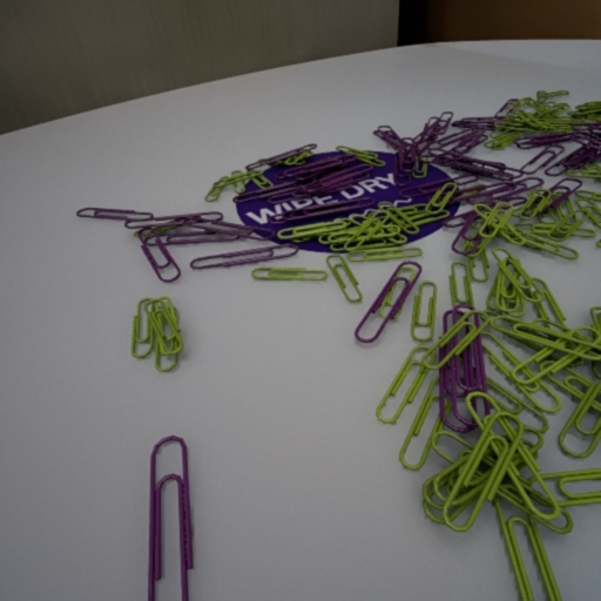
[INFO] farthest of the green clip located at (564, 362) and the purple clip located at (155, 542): green clip
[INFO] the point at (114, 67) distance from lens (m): 0.392
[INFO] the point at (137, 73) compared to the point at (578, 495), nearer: point at (578, 495)
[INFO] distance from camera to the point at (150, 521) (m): 0.094
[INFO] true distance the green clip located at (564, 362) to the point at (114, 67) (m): 0.456
